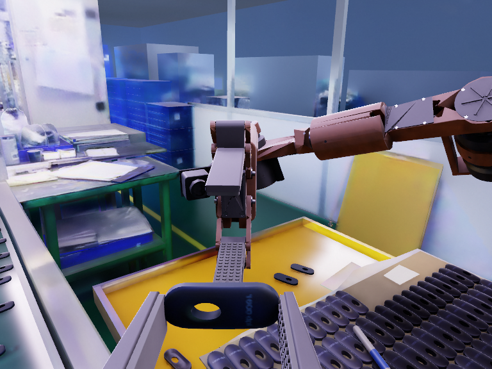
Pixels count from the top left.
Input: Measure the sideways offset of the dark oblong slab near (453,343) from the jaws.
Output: 27.9 cm right
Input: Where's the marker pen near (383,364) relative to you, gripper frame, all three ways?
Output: 17.0 cm right, 19.8 cm down and 18.4 cm forward
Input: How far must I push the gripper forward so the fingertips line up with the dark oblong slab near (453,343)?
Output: 23.0 cm
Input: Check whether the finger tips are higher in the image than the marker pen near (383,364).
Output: yes
